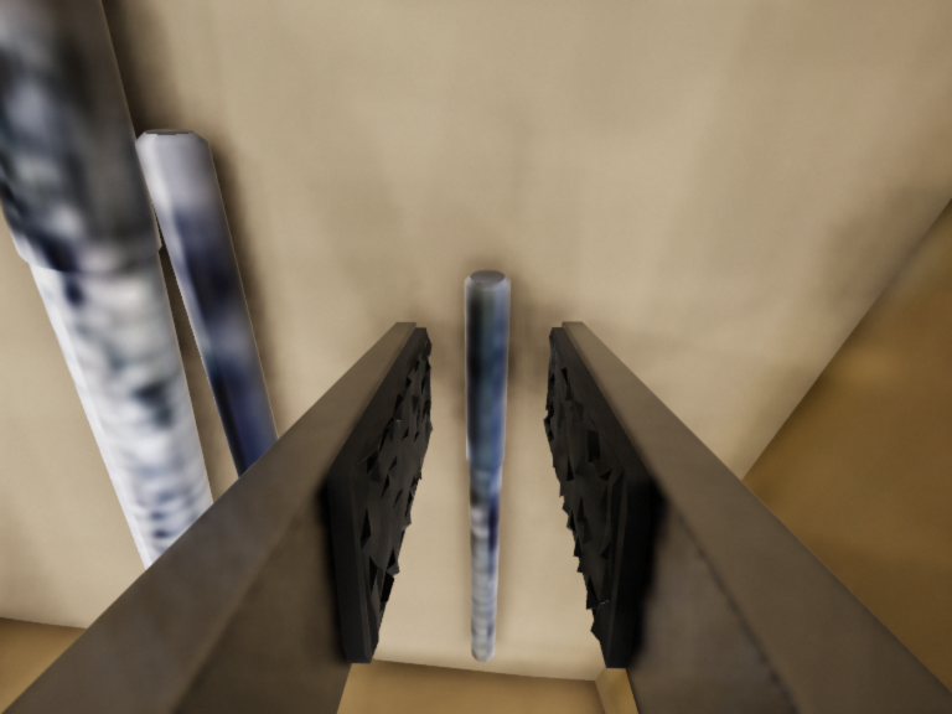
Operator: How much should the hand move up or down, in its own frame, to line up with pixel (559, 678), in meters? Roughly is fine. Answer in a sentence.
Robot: The up/down offset of pixel (559, 678) from the tool axis, in the tool frame, is 0.14m down.
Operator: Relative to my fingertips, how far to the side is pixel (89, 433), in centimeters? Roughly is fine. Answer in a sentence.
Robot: The sideways correction needed to align the end effector with pixel (89, 433) is 10cm to the left.
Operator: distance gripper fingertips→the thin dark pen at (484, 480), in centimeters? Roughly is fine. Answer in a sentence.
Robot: Distance from the claw tips to the thin dark pen at (484, 480) is estimated at 3cm.
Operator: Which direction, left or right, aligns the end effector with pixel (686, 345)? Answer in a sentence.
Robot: Horizontally, pixel (686, 345) is offset from the gripper to the right.
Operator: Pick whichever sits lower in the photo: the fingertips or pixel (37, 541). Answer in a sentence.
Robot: In the photo, pixel (37, 541) appears lower than the fingertips.
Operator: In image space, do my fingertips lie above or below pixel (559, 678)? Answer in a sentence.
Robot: The fingertips appear above pixel (559, 678) in the photo.
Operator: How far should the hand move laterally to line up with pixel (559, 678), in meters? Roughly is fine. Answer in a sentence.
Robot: With respect to the gripper tips, the lateral displacement of pixel (559, 678) is 0.03m to the right.
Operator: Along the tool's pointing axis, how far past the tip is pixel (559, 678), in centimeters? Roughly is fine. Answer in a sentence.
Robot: The along-axis distance from the fingertips to pixel (559, 678) works out to 4cm.
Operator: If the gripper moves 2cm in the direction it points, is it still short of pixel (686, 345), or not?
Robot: No
